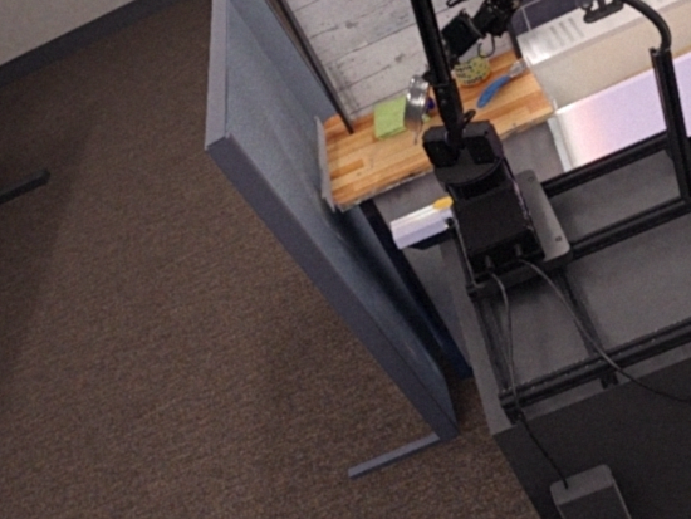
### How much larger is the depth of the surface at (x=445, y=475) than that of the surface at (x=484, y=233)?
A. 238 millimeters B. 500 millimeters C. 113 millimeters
B.

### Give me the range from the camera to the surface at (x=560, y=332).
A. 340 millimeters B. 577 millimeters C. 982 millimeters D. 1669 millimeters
C.

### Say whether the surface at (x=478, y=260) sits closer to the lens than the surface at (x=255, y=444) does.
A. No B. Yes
B.

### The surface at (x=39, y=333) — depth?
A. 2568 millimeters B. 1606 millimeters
A.

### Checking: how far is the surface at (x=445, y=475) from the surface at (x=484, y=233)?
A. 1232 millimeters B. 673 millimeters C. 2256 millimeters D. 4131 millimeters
B.

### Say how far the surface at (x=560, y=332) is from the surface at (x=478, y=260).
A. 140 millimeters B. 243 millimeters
A.

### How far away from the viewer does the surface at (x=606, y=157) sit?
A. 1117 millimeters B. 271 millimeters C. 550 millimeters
A.

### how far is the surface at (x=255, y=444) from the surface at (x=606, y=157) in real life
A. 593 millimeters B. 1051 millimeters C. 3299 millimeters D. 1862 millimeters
B.

